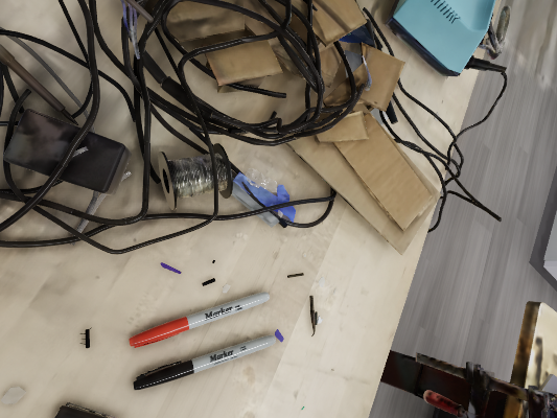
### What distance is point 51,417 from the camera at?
277 mm.

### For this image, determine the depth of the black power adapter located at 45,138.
270 mm.

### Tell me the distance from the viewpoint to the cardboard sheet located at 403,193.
424 mm.

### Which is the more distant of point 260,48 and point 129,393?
Point 260,48.

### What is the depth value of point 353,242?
424 mm.

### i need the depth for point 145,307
316 mm.

